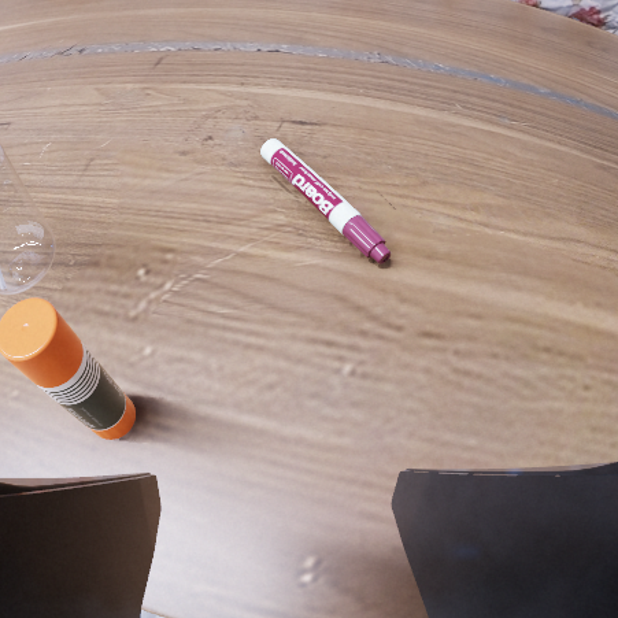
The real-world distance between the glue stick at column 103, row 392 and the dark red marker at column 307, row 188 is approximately 18.4 cm.
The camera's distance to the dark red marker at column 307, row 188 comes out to 31.1 cm.
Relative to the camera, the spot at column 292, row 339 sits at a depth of 27.1 cm.
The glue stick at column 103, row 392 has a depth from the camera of 20.0 cm.
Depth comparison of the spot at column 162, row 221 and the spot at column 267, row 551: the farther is the spot at column 162, row 221.
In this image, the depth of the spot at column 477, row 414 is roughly 25.1 cm.
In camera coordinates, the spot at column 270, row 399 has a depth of 25.2 cm.
